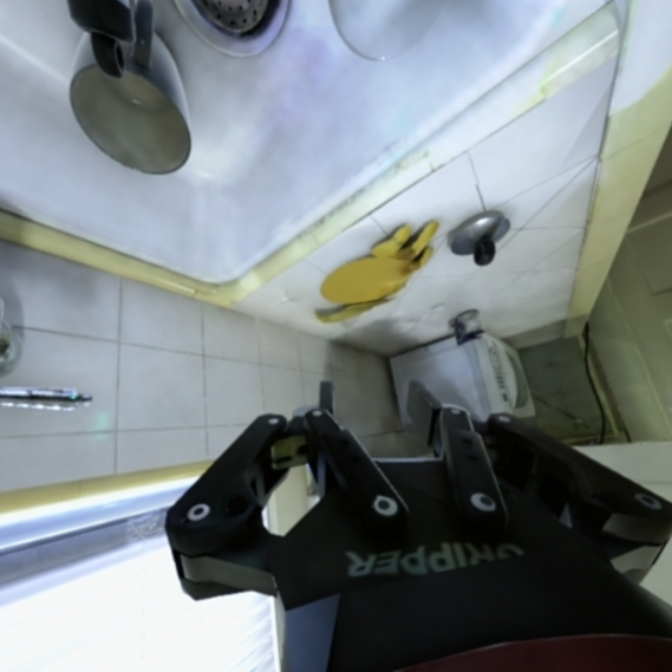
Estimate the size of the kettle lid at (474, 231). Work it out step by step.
Real span ≈ 5.3 cm
Edges: (460, 223), (496, 243)
Span in pixels = √((496 − 460)² + (243 − 223)²) = 41 px
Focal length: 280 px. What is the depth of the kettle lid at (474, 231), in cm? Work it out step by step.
Depth = focal length × real span ÷ span in pixels = 280 × 5.3 ÷ 41 = 36.2 cm
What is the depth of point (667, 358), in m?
0.97
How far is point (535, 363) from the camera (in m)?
1.11
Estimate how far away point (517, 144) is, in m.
0.27
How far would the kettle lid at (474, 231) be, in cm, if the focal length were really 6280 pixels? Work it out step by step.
Depth = focal length × real span ÷ span in pixels = 6280 × 5.3 ÷ 41 = 811.8 cm
